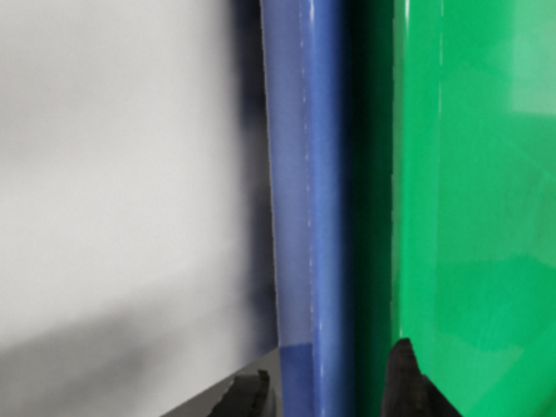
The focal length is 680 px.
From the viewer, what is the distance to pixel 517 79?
0.229 metres

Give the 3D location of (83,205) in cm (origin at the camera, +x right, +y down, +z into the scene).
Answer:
(-3.9, -0.1, 13.7)

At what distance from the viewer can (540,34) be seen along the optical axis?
0.782ft

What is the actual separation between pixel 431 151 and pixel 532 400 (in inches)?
8.31

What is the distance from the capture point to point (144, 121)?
146 millimetres

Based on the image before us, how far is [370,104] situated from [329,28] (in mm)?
19

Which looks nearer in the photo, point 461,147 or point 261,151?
point 261,151

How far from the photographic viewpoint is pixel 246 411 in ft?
0.296

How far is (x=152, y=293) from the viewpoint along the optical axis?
0.503ft

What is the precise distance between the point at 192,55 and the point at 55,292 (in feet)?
0.192

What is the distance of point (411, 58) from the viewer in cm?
11.7

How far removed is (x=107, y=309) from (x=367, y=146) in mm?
65

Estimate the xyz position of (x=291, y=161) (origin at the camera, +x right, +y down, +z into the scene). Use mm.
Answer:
(3, -11, 162)

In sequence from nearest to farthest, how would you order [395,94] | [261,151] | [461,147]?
1. [395,94]
2. [261,151]
3. [461,147]

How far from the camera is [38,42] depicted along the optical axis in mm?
126

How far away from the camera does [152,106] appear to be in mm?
146

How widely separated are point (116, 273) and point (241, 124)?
4.7cm

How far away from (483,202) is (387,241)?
91 millimetres

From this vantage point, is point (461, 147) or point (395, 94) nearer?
point (395, 94)

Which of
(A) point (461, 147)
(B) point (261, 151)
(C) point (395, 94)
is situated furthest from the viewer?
(A) point (461, 147)

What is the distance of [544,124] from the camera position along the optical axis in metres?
0.255

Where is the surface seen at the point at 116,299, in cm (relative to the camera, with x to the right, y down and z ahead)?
(-3.4, 1.9, 14.6)
